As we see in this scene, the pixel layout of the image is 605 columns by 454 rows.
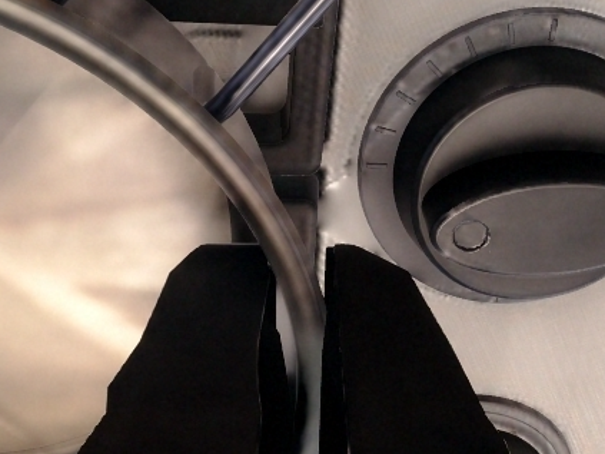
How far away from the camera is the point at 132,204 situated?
0.437 ft

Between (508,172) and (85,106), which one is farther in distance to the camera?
(508,172)

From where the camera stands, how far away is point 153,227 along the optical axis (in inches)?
5.32

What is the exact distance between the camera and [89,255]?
0.451 ft

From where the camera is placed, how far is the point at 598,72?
0.182 m

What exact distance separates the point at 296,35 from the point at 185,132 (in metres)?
0.013

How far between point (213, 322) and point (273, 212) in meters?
0.012

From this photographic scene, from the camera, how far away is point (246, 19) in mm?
162

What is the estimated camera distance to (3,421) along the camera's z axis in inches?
6.01

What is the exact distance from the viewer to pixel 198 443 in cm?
8.8

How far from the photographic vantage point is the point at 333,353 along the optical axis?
3.93 inches

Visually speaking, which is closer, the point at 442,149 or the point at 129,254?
the point at 129,254

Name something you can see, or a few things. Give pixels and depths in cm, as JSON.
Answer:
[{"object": "stove knob", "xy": [537, 221], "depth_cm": 18.0}]

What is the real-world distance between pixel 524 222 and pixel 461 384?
0.089 metres

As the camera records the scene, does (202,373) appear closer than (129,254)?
Yes

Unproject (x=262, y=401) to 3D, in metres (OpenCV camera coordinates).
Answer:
(-0.003, 0.015, 0.095)

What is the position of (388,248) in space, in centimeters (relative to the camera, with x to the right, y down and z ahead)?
(1.6, 0.4, 20.6)
